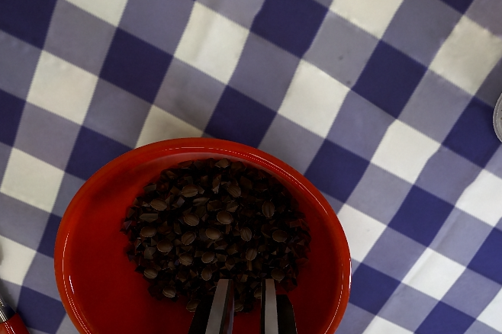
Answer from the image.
Operator: how far forward must the claw go to be level with the red bowl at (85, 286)
Report lengths in meters.
Robot: 0.015 metres.
Operator: Which way is the red bowl, left or right of the gripper jaws?
Robot: Left, judging by the image.
Operator: How much farther forward along the gripper's pointing direction is the point at (397, 226) than the fingertips, in meters?
Robot: Estimated 0.065 metres.
Operator: What's the along-axis gap between the gripper tips and the point at (116, 159), in meters?
Robot: Roughly 0.008 metres ahead of the tips.
Operator: In the image from the wrist camera, what shift lines the gripper up on the point at (116, 159), in meters?
Robot: The offset is 0.063 metres left and 0.066 metres up.
Operator: Is the point at (397, 226) located on the left relative to the gripper in this image? Answer yes or no.
Robot: no
